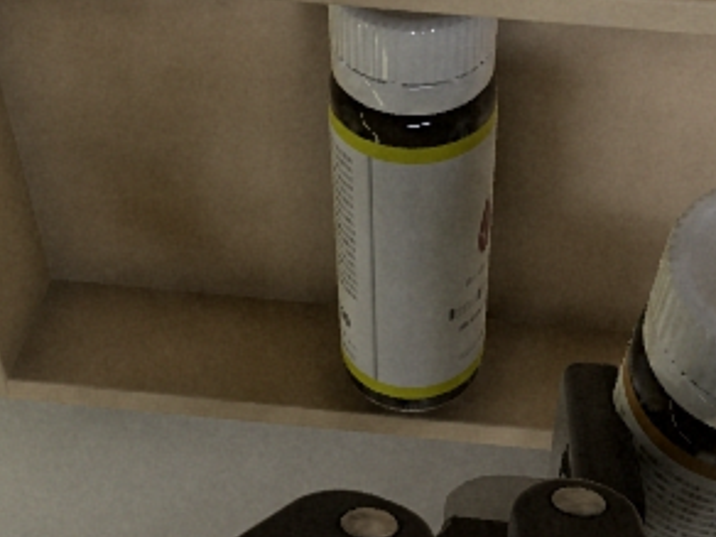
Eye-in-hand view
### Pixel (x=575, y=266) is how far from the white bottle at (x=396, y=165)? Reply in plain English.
Roughly 5.5 cm.

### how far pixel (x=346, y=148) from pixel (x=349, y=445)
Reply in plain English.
I get 10.7 cm.

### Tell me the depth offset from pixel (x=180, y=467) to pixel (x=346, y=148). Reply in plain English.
Approximately -10.7 cm.

